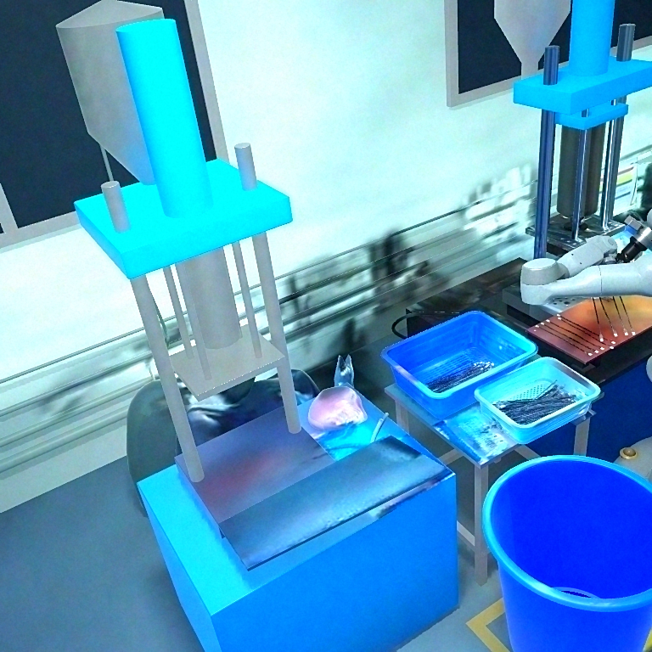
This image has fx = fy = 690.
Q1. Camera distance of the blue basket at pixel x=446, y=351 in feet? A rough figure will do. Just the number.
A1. 8

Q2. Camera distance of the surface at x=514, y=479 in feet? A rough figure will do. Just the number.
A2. 7

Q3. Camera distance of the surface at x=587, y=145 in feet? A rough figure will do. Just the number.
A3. 8

